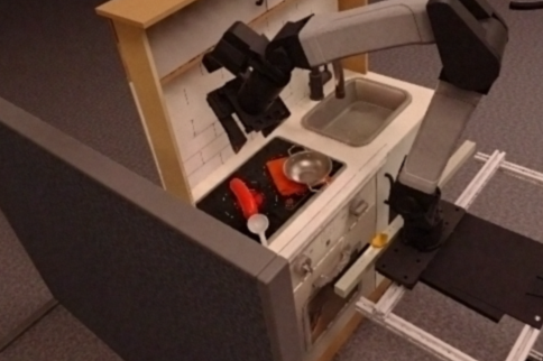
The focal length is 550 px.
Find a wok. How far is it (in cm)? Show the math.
Pixel: (321, 165)
Opposite edges: (286, 160), (327, 176)
Size in pixels = √((327 - 286)² + (176 - 160)²) = 44 px
Actual size ≈ 8.8 cm
Distance = focal length × actual size / size in pixels = 550 × 8.8 / 44 = 110.0 cm
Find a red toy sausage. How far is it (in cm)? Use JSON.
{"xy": [248, 205], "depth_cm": 103.4}
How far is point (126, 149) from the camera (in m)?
2.37
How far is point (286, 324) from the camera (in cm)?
72.0
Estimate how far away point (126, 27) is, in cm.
83.3
